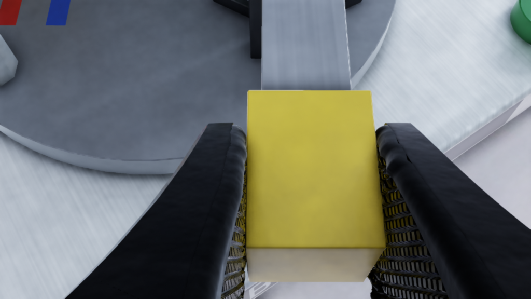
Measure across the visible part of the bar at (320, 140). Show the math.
Actual size ≈ 1.8 cm
Edge pixels: (246, 140), (376, 140)
Size in pixels = 376 − 246 = 130 px
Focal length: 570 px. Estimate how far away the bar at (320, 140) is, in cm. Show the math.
Distance from the camera = focal length × actual size ÷ size in pixels = 570 × 1.8 ÷ 130 = 7.9 cm
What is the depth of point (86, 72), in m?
0.164
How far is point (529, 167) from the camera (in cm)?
18.7
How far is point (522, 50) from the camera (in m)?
0.180
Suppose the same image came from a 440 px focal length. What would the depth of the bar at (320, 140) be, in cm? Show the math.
Distance from the camera = focal length × actual size ÷ size in pixels = 440 × 1.8 ÷ 130 = 6.1 cm
